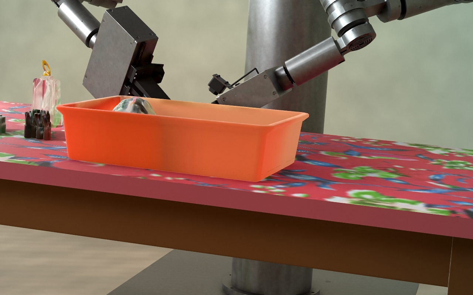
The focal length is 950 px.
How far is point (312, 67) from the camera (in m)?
1.392
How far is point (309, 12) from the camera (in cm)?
169.4
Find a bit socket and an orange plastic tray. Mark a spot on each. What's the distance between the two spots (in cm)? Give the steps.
Bit socket: pixel (38, 131), depth ≈ 137.5 cm
Orange plastic tray: pixel (270, 149), depth ≈ 116.2 cm
Gap across the image ≈ 32.9 cm
Depth gap = 137.5 − 116.2 = 21.3 cm
Straight-line distance = √(gap across the image² + depth gap²) = √(32.9² + 21.3²) = 39.2 cm
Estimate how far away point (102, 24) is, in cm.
146.9
